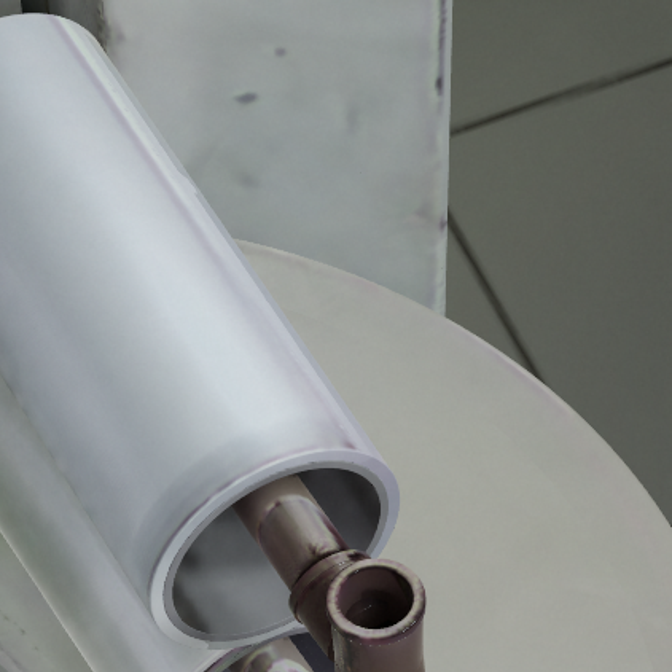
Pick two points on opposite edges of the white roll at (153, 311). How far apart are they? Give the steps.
True size ≈ 9.7 cm
Endpoints: (18, 402), (242, 253)
Size in pixels = √((242 − 18)² + (402 − 253)²) = 269 px
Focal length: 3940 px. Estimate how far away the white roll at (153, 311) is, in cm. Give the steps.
Depth = focal length × true size ÷ size in pixels = 3940 × 9.7 ÷ 269 = 142.1 cm
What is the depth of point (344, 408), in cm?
138.1
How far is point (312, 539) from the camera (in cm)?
133.2
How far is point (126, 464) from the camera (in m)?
1.367
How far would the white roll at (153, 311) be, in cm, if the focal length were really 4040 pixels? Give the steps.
Depth = focal length × true size ÷ size in pixels = 4040 × 9.7 ÷ 269 = 145.7 cm
